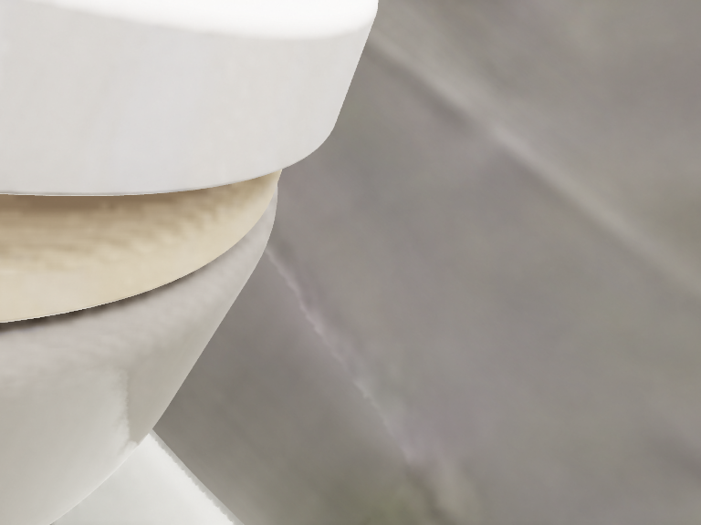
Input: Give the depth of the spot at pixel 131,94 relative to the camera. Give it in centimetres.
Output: 15.5 centimetres
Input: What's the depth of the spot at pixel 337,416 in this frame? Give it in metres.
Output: 0.651 metres
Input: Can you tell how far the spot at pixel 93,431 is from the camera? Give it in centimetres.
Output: 22.6 centimetres
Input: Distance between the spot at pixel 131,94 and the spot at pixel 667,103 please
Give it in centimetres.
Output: 47.2 centimetres
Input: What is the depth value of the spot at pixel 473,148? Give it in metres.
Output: 0.599 metres
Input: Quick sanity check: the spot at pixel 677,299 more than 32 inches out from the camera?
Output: no
